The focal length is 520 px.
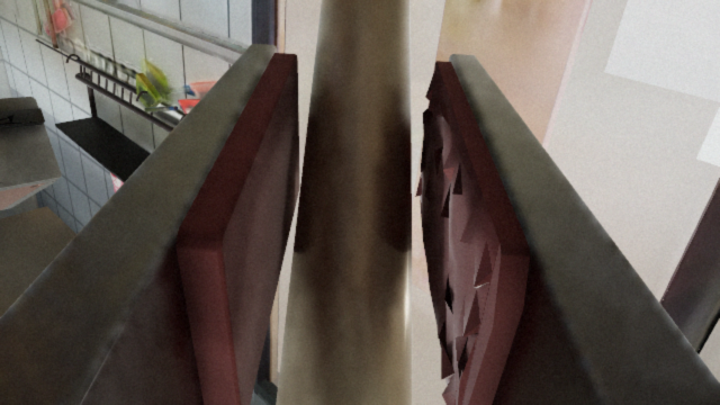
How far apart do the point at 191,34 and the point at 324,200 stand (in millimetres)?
989

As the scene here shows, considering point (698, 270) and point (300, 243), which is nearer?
point (300, 243)

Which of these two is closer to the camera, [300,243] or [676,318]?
[300,243]

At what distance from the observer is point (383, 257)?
0.203ft

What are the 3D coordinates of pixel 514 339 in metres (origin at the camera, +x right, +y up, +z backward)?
(0.011, -0.010, -0.037)

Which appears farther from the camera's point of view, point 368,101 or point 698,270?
point 698,270

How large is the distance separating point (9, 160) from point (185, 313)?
10.50 inches

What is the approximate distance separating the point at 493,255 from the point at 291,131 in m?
0.039

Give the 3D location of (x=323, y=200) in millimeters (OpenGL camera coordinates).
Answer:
(-4, 0, -64)

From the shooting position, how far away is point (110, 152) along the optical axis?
1.195 metres

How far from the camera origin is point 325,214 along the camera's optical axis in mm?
63

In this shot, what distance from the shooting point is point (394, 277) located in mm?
62

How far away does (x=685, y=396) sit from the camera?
0.080 ft

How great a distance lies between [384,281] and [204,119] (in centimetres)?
2.7

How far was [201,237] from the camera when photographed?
0.114 feet

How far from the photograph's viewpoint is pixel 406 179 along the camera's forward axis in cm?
6.8

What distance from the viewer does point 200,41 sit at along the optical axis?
93.2 cm

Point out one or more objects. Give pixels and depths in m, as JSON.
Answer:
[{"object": "large steel ladle", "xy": [354, 156], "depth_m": 0.065}]
